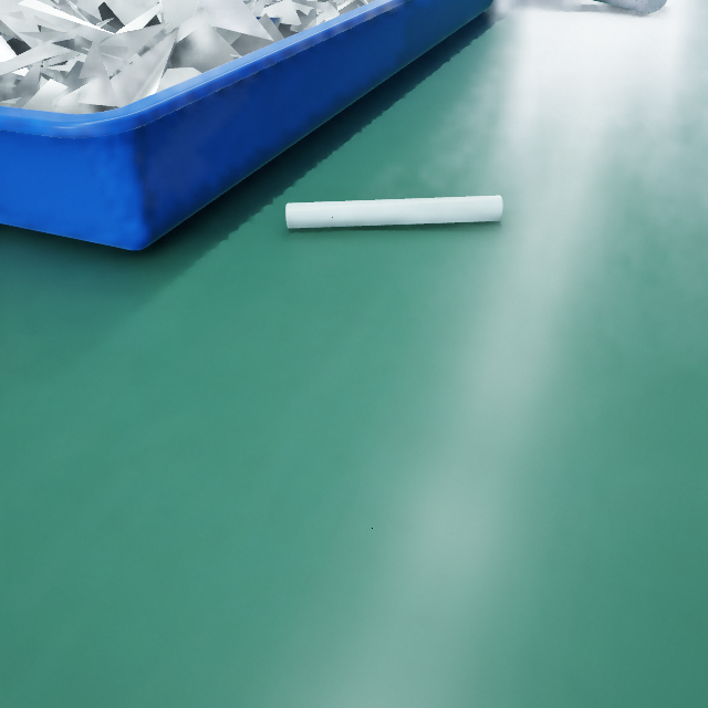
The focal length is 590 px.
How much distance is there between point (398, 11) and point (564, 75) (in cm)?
7.6

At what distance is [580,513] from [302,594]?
37 mm

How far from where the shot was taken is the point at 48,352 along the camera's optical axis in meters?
0.11

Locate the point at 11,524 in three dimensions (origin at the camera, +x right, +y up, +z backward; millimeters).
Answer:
(-46, -23, -80)

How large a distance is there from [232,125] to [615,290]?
99mm

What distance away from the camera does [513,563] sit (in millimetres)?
72

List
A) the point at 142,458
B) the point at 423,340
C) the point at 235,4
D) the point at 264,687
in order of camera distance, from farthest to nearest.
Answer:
the point at 235,4 > the point at 423,340 > the point at 142,458 > the point at 264,687

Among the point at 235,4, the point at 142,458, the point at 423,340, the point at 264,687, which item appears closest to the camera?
the point at 264,687

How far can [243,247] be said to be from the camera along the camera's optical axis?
0.14 meters

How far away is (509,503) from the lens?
0.260 ft

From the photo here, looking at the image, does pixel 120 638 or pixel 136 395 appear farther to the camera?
pixel 136 395

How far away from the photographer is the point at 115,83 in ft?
0.47

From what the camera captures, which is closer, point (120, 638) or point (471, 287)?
point (120, 638)

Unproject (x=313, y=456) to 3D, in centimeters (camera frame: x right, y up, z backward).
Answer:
(-0.6, -1.5, -8.7)

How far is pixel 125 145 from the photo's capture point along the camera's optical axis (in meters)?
0.12

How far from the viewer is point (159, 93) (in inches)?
4.73

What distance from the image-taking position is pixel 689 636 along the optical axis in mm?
65

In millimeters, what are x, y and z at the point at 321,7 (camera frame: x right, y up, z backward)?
(-13, 139, -237)

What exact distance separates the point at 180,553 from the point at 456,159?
0.14 meters

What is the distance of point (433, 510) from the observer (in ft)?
0.26

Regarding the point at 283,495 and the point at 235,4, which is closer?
the point at 283,495

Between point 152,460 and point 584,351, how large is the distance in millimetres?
74

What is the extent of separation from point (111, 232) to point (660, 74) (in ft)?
0.75
